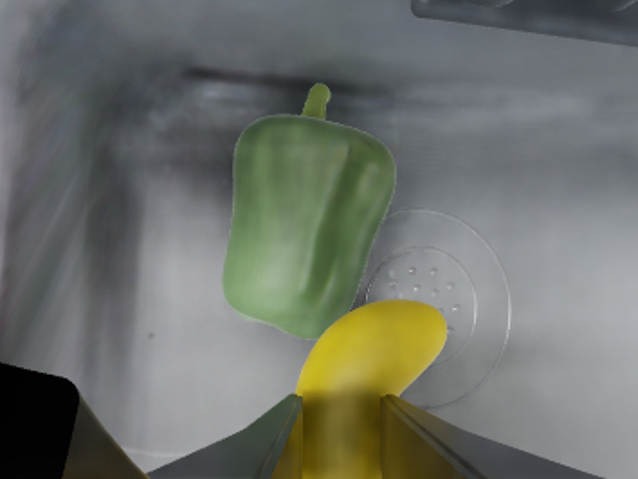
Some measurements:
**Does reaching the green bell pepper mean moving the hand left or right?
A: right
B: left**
B

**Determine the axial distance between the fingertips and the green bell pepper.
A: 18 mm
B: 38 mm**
B

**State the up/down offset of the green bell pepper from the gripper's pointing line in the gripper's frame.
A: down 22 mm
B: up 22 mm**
B

